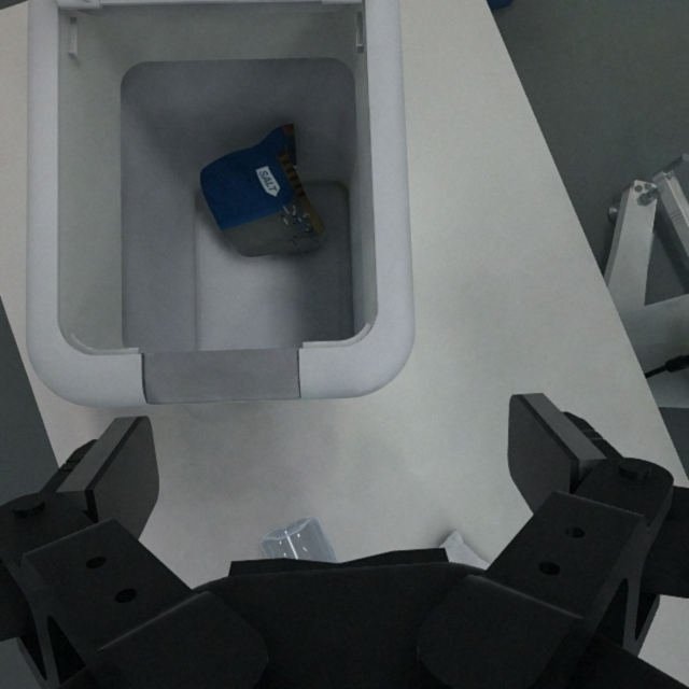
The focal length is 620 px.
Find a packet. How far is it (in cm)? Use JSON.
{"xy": [259, 173], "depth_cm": 52.8}
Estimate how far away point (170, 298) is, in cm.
53.7
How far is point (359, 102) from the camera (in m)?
0.374
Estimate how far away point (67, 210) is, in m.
0.311
